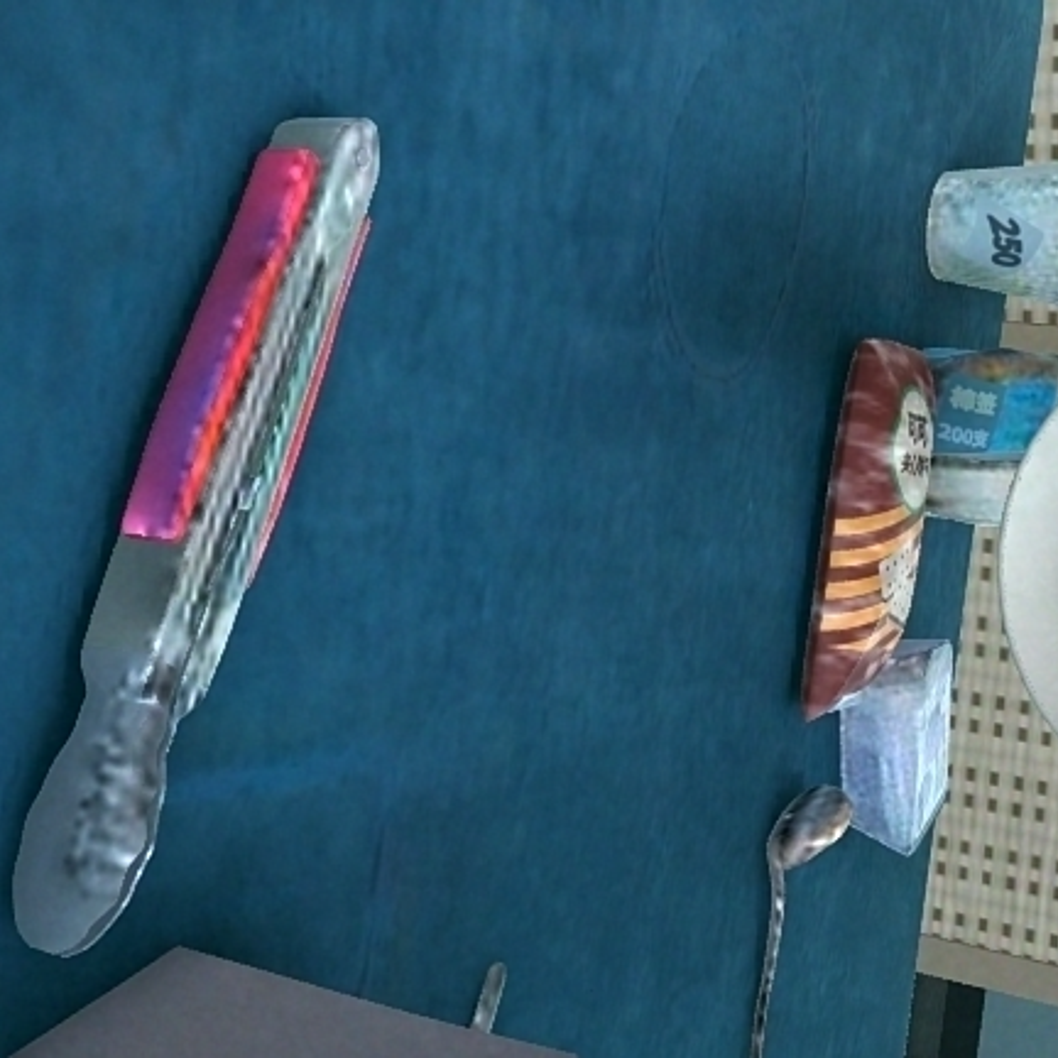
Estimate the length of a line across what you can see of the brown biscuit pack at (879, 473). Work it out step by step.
Actual span ≈ 16.7 cm
Opposite edges: (846, 707), (898, 342)
Span in the image = √((898 - 846)² + (707 - 342)²) = 369 px
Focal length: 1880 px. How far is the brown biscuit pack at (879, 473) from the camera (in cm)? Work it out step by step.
Depth = focal length · actual span / span in the image = 1880 · 16.7 / 369 = 85.1 cm
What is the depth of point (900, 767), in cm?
90.0
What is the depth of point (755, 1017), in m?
0.845
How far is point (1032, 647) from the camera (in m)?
0.496
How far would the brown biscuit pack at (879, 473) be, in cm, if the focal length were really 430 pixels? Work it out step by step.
Depth = focal length · actual span / span in the image = 430 · 16.7 / 369 = 19.5 cm
